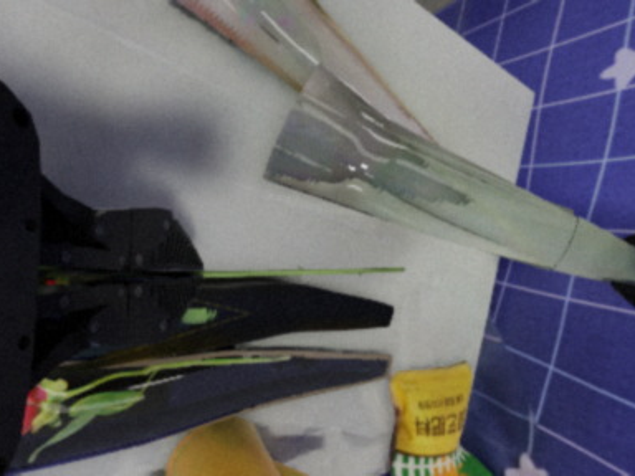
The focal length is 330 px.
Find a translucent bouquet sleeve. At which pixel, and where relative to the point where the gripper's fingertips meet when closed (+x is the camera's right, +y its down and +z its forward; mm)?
(399,177), offset (161, -78, 108)

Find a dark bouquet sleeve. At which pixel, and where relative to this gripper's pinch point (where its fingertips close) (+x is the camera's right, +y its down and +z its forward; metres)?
(131, 397), offset (-0.058, 0.100, 0.046)

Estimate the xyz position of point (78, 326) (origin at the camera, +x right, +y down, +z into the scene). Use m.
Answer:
(-0.077, 0.029, 0.104)

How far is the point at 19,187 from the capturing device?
0.065m

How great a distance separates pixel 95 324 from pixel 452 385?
500 mm

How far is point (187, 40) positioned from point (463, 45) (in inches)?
14.36

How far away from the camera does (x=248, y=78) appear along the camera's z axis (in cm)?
30.9

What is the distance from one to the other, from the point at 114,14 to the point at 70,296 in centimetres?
26.2

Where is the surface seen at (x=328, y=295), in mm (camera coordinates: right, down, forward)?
(12, 63, 365)

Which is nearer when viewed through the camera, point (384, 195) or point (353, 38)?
point (384, 195)

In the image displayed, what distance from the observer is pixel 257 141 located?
1.049 feet

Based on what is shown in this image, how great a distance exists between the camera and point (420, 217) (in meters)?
0.316

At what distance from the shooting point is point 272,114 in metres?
0.324

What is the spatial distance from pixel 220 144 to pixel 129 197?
9.2 centimetres

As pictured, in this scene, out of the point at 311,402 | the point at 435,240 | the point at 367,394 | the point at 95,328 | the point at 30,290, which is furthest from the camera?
the point at 435,240

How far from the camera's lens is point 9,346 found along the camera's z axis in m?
0.063

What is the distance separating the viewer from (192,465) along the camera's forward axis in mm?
281

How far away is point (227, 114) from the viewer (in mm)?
303

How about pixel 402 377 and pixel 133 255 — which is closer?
pixel 133 255
